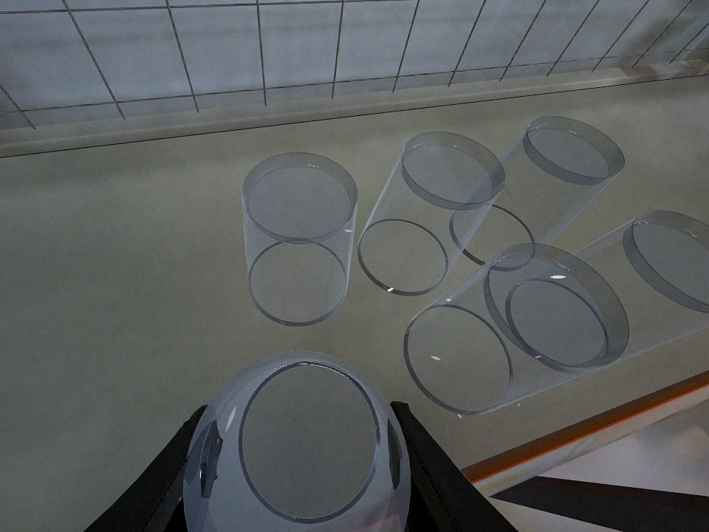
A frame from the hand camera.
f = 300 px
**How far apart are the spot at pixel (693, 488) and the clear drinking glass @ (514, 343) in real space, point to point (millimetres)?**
Around 1605 mm

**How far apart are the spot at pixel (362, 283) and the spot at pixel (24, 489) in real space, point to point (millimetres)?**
Around 203 mm

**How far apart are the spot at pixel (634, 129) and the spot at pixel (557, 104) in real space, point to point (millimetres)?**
Around 82 mm

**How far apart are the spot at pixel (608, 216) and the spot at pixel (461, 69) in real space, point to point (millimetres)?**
Around 233 mm

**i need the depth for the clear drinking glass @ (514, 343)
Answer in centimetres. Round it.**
Around 12 cm

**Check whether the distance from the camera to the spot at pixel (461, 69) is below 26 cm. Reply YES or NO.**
NO

